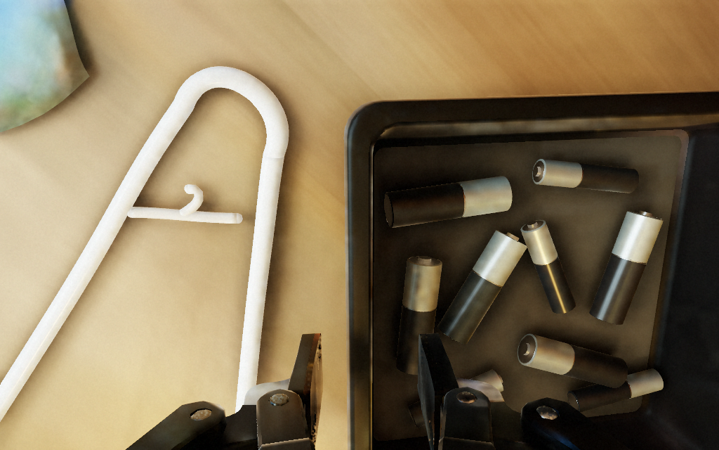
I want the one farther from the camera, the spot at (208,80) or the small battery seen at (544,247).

small battery seen at (544,247)

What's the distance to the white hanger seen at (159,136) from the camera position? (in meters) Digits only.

0.201

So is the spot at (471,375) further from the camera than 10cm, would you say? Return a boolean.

True

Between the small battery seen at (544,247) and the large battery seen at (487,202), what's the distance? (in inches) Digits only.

1.4

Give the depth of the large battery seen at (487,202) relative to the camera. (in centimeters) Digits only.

21.7

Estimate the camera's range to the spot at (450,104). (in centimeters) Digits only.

17.1

